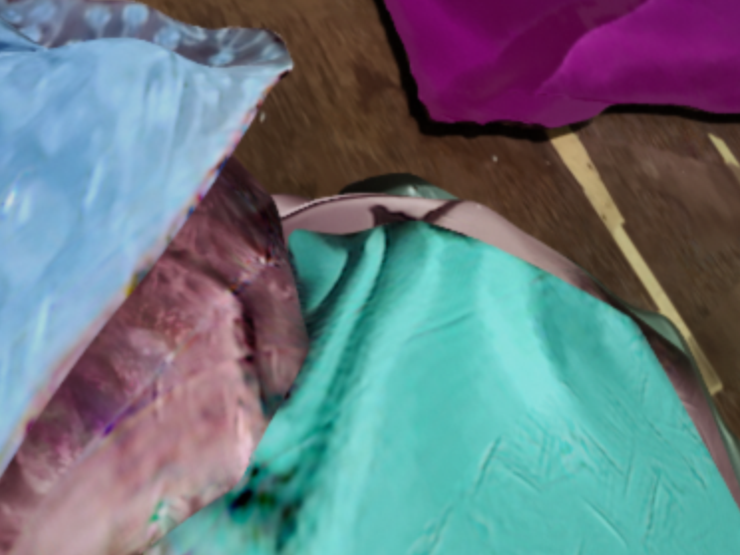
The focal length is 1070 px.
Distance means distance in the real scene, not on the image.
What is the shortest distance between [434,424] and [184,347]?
3.35 inches

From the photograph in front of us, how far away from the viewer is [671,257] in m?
0.688

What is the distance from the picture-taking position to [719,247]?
28.15 inches

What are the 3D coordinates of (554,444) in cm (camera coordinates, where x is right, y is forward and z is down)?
(6.3, 37.3, 5.7)

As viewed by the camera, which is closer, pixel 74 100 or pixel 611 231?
pixel 74 100

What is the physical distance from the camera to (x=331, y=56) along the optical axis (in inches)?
24.23

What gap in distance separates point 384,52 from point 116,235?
14.17 inches

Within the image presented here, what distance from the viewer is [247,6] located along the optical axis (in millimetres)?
600

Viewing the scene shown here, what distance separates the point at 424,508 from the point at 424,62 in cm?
34.8

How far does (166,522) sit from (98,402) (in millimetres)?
40

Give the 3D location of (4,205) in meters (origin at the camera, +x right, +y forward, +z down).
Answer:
(-0.107, 0.308, -0.021)

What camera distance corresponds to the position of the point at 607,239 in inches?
26.22

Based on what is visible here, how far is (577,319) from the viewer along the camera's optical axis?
16.34 inches

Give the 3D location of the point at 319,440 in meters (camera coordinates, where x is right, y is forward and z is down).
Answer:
(-0.016, 0.338, 0.051)

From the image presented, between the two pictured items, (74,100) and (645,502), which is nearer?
(74,100)

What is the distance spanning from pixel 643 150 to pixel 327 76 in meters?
0.238

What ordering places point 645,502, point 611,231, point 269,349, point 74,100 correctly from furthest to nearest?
point 611,231
point 645,502
point 269,349
point 74,100

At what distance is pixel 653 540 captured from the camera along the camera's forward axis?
0.384 metres

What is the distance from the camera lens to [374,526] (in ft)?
1.086

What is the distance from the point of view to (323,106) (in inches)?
23.51

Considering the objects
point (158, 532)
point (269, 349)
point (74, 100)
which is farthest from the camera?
point (269, 349)

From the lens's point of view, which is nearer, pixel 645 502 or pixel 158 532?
pixel 158 532

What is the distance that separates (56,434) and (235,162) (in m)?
0.142
